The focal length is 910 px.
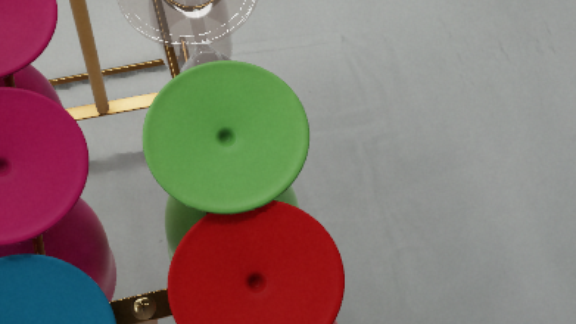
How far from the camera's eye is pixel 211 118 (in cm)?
41.7

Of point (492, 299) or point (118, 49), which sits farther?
point (118, 49)

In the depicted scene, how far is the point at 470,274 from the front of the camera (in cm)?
74.4

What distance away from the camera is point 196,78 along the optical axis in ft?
1.38

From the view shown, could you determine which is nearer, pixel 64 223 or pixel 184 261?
pixel 184 261

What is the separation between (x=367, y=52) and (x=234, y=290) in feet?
1.52

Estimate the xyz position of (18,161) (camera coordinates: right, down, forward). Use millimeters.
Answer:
(-118, 0, 397)

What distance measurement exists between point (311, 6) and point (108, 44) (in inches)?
7.34

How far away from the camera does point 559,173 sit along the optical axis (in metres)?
0.78

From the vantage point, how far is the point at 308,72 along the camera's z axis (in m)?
0.80

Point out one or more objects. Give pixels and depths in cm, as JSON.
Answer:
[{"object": "red wine glass", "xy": [232, 311], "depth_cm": 38.3}, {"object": "green wine glass", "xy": [249, 162], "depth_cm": 40.9}]

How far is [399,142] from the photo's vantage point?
0.78 m

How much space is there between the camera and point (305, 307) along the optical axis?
0.38 m

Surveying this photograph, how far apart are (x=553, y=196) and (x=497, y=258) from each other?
7.6 centimetres

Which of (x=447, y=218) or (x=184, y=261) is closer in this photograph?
(x=184, y=261)

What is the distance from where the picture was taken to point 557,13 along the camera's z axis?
0.84 meters

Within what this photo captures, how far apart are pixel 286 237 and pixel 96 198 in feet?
1.28

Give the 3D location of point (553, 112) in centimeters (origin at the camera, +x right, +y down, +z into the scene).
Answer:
(23.4, -4.4, 80.2)
